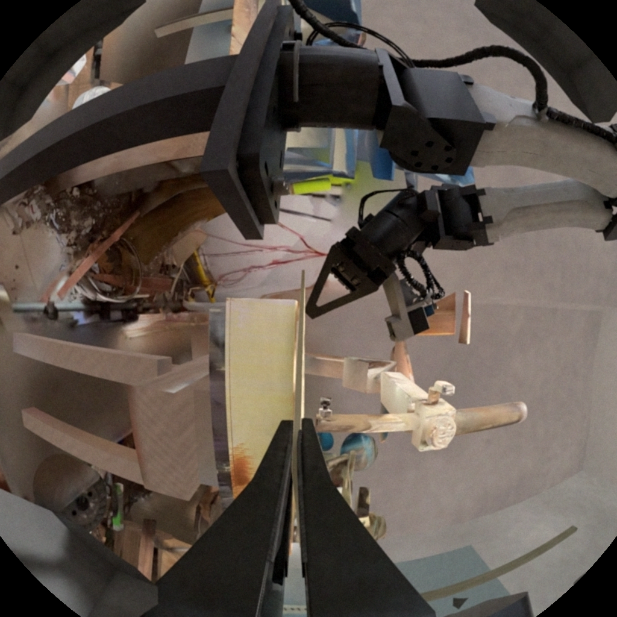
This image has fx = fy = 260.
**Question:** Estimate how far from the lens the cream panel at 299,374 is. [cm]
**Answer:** ~10.6 cm.

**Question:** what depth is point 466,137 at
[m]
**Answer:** ~0.130 m.

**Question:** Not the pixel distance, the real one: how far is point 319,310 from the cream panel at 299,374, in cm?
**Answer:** ~18.5 cm.

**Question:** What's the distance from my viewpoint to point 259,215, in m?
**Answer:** ~0.140 m.

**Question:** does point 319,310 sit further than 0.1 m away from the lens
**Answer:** Yep.

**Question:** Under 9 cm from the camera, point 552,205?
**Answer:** Nope.

